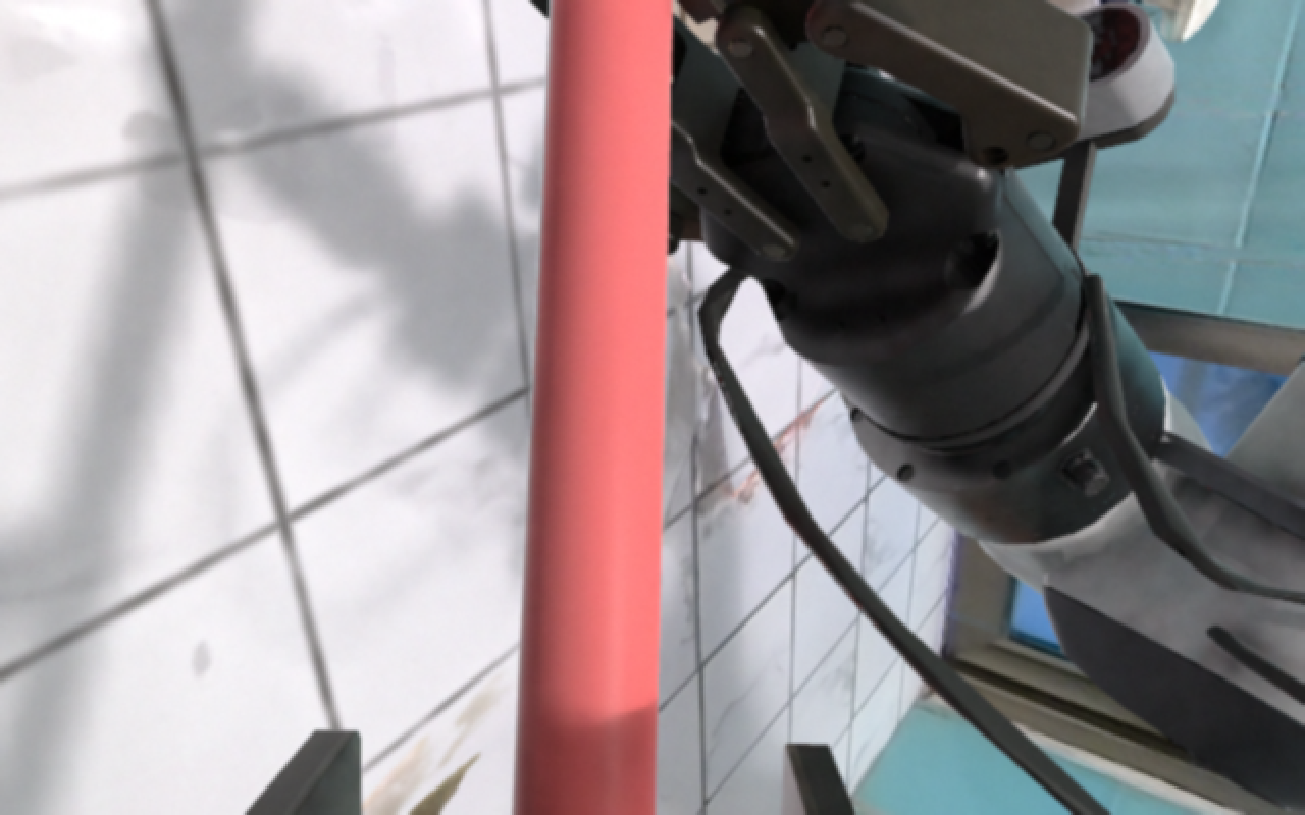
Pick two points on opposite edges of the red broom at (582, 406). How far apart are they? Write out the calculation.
Physical span ≈ 2.4 cm
Edges: (530, 405), (664, 409)
Apparent span = √((664 − 530)² + (409 − 405)²) = 134 px
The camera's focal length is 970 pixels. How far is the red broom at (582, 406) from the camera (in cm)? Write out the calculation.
Distance = focal length × physical span / apparent span = 970 × 2.4 / 134 = 17.4 cm
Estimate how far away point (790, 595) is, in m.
0.858
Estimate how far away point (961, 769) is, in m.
1.194
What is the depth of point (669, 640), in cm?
69.5
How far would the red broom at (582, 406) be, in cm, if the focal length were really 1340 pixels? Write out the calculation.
Distance = focal length × physical span / apparent span = 1340 × 2.4 / 134 = 24.0 cm
